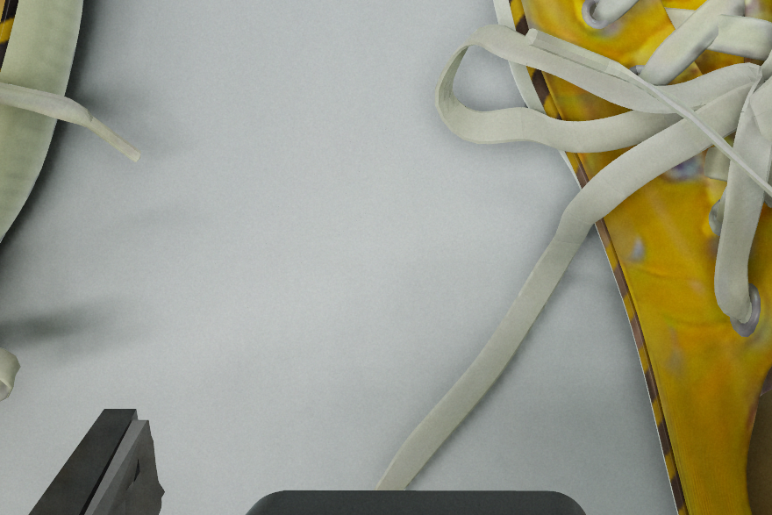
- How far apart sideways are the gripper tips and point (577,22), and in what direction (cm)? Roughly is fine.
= right 2
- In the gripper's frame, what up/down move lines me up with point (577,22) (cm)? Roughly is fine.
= up 3
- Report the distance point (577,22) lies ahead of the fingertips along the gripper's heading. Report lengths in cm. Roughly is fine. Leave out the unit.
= 11
